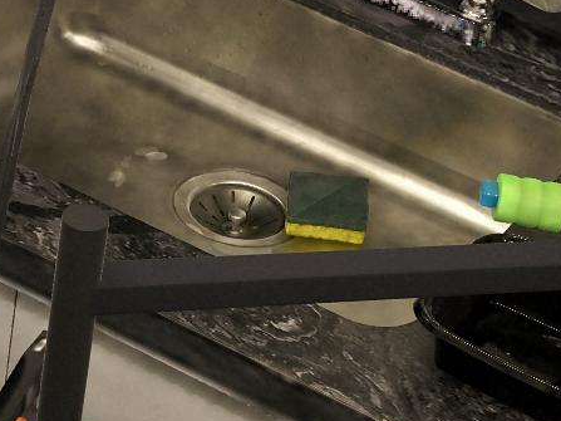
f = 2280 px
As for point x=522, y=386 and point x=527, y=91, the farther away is point x=527, y=91.
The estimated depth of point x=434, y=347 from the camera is 1.58 meters.
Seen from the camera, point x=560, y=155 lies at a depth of 1.95 meters.
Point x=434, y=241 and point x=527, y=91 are 0.16 meters apart.
